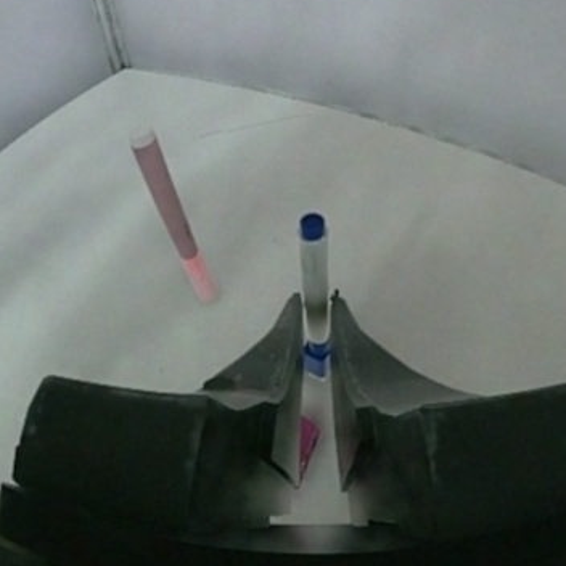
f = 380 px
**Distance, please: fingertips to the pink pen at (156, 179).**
3.3in away.

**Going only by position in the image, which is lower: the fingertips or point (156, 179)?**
In the image, the fingertips appear lower than point (156, 179).

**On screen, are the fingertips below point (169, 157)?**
Yes.

